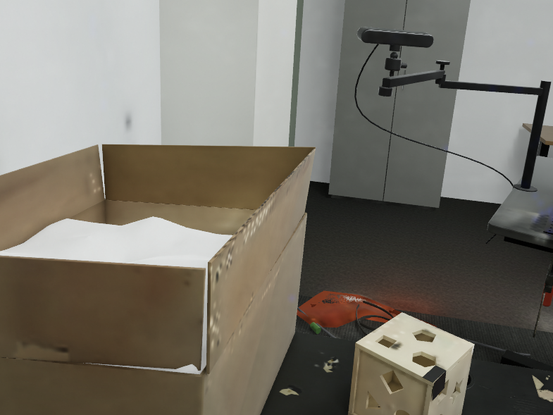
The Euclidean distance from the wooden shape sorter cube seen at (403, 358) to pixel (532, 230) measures 58.0 centimetres.
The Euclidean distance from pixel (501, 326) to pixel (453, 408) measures 187.6 centimetres.
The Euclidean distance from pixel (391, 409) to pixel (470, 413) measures 17.7 centimetres.
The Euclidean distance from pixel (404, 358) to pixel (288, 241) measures 25.9 centimetres.
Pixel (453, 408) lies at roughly 83.1 centimetres from the camera.
